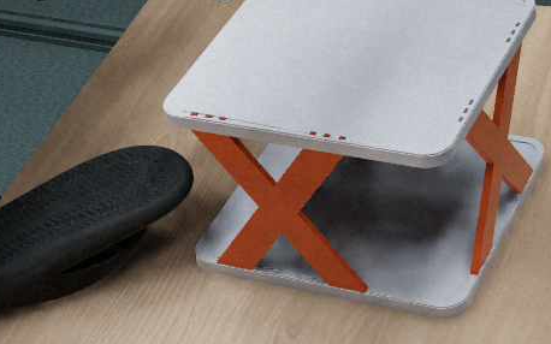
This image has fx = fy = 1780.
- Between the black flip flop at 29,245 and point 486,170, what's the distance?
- approx. 1.3ft
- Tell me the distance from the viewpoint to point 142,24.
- approx. 6.3ft
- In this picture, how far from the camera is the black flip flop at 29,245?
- approx. 5.1ft
